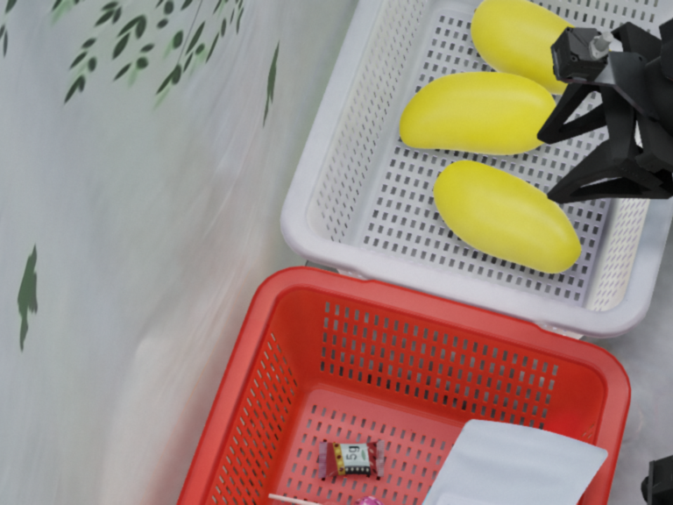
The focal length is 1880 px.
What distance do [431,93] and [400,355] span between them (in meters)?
0.206

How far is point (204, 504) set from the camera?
123.3 centimetres

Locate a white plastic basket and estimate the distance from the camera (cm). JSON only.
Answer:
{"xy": [308, 229], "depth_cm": 132.7}

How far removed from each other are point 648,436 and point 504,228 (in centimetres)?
18.4

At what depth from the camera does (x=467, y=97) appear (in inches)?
56.50

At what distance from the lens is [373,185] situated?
146.1 cm

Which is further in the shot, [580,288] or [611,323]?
[580,288]

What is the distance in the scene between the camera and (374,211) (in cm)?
145.6

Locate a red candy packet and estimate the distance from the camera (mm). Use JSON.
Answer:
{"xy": [358, 453], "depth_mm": 1346}

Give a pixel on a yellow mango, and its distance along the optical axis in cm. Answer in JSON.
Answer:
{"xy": [505, 112], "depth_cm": 143.2}

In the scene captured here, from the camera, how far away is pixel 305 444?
1.360 m

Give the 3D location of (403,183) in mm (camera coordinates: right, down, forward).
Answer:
(52, -54, 1463)

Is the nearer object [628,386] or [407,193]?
[628,386]

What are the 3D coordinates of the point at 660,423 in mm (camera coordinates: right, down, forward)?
(236, 125, 1372)

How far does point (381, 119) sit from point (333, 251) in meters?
0.181

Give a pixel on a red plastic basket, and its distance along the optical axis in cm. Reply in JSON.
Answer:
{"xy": [570, 408], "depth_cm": 131.8}

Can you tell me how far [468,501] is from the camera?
1.230 meters

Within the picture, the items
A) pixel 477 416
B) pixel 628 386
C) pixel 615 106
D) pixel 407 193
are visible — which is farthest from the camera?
pixel 407 193

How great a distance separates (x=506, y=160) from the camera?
57.99 inches

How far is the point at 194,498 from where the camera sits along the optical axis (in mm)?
1233

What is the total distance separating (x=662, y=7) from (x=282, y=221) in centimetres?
37.3
